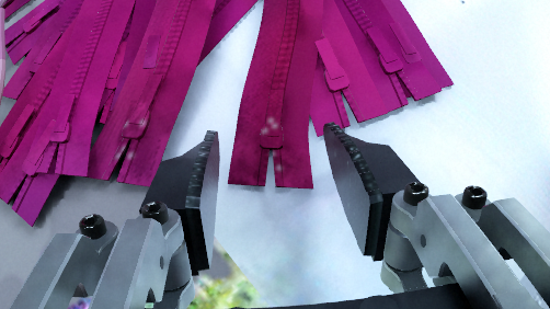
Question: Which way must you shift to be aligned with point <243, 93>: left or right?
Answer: Left, I think.

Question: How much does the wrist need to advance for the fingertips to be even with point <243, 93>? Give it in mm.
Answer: I'd say 28 mm.

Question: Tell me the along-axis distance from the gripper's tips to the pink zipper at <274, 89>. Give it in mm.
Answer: About 27 mm, forward only.

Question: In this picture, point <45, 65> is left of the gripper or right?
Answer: Pretty sure it's left.

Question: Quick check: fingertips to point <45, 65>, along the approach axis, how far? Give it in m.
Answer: Approximately 0.042 m.

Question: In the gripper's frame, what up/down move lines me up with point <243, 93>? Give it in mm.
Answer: The up/down offset of point <243, 93> from the tool axis, in the tool frame, is 10 mm up.

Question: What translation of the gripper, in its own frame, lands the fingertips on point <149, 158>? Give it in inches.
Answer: The TCP reaches point <149, 158> after a tool-frame translation of 1.9 in left, 0.4 in down and 0.2 in forward.

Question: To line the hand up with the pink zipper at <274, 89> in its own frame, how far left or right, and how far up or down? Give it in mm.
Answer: Move the gripper 3 mm right and 13 mm up.

